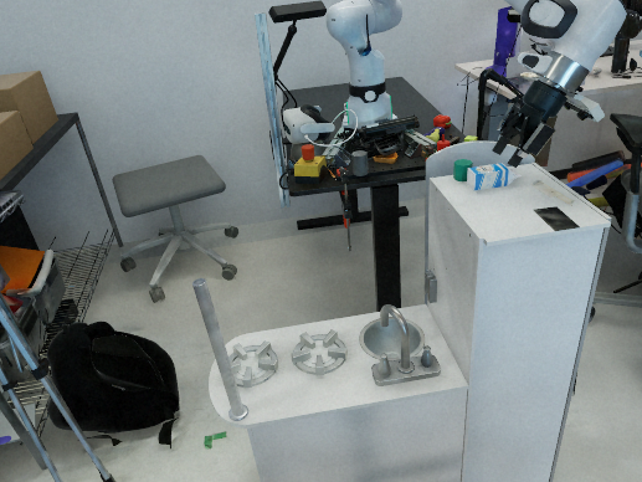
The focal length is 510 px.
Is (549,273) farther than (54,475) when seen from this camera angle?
No

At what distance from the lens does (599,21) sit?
3.036ft

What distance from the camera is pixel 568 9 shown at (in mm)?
946

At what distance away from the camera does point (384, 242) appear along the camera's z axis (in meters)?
1.642

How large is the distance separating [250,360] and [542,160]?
60.78 inches

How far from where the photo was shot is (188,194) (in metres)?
2.176

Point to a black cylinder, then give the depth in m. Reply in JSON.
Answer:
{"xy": [411, 124], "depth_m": 1.610}

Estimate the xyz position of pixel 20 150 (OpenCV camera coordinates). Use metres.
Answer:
(-1.088, -0.326, 1.841)

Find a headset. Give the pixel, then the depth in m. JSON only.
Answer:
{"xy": [293, 124], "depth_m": 1.557}

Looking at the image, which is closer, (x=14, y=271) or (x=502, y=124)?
(x=502, y=124)

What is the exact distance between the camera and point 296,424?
3.649 feet

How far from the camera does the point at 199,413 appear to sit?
66.91 inches

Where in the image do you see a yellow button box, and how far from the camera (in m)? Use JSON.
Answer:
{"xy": [316, 173], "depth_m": 1.450}

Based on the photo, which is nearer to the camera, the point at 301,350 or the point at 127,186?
the point at 301,350

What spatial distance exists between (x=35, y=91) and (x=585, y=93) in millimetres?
2077

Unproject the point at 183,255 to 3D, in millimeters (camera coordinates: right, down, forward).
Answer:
(-706, 73, 2600)

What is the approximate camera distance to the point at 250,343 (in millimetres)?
1307

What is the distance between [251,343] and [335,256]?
118.7cm

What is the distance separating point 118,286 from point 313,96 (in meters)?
1.282

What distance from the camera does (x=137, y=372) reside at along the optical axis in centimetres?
163.4
